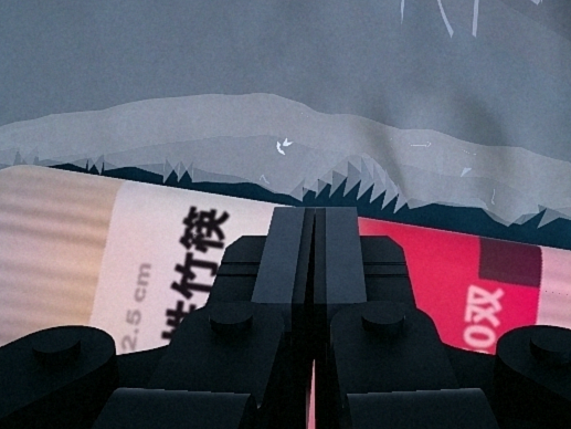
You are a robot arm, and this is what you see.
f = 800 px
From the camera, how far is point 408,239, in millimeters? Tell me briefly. 231 mm, roughly.
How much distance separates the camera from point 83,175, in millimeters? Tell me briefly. Maybe 245 mm.
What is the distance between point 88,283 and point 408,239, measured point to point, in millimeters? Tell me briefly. Approximately 93 mm.
